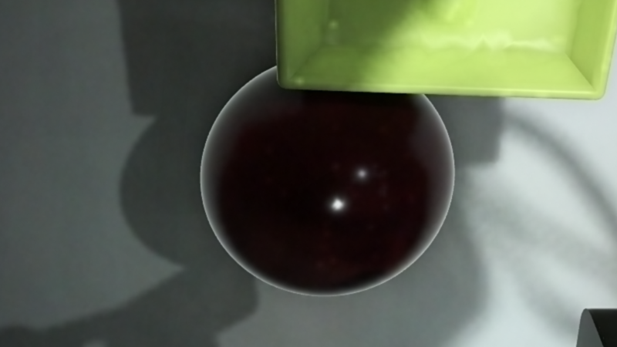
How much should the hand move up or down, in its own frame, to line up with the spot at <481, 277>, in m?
Down by 0.046 meters.

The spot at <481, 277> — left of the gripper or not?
Nope.

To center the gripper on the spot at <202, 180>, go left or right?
Left.

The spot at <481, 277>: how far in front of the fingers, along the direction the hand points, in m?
Around 0.072 meters.

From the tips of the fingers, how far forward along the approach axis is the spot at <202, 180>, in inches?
Around 1.4 inches.

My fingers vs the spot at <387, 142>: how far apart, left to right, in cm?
Right by 1.5 centimeters.

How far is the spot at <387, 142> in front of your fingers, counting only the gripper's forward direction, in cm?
Around 2.9 centimeters.

